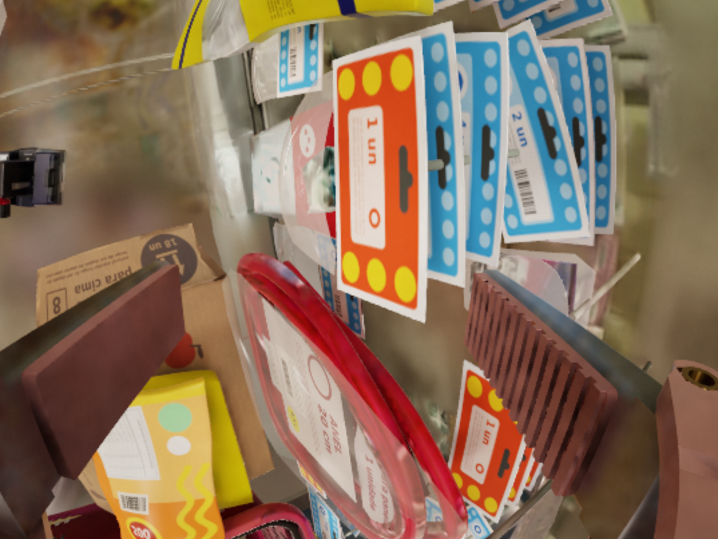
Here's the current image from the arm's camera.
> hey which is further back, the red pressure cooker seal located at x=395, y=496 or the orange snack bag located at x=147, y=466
the orange snack bag
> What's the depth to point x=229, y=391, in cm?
33.6 cm
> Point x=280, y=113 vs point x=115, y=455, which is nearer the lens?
point x=115, y=455
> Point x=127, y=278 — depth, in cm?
7.6 cm
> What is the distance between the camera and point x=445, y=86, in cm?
13.1 cm
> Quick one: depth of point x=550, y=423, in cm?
5.5 cm
